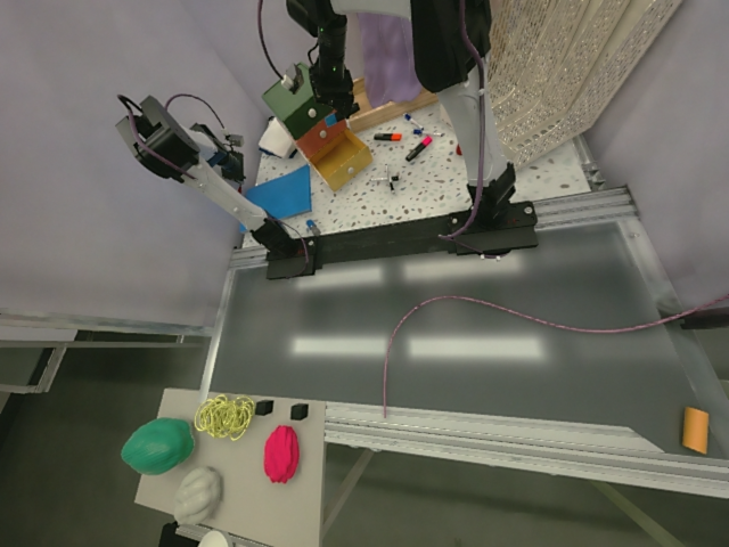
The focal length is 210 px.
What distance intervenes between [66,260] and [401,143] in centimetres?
94.3

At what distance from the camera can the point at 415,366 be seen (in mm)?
522

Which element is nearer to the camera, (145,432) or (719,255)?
(719,255)

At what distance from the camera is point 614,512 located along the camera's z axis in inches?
33.52

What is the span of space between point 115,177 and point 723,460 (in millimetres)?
1349

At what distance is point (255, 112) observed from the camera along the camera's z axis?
3.389ft

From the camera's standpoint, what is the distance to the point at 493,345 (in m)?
0.486

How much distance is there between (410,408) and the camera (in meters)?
0.497

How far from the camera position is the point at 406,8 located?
0.941 ft

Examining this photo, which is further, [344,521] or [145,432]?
[344,521]

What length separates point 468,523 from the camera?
0.967 m

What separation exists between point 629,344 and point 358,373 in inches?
22.27

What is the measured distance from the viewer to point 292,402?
589 mm

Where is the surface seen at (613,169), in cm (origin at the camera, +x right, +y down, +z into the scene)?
(62.3, -26.1, 53.6)

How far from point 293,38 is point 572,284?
1.216 m

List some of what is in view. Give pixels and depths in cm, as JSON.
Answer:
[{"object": "orange cylinder", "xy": [694, 418], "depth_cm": 35.4}, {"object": "pink cloth", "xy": [279, 455], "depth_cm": 51.8}]

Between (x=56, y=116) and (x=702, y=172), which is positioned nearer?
(x=702, y=172)

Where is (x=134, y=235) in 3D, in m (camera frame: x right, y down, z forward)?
(-0.617, -0.103, 0.575)
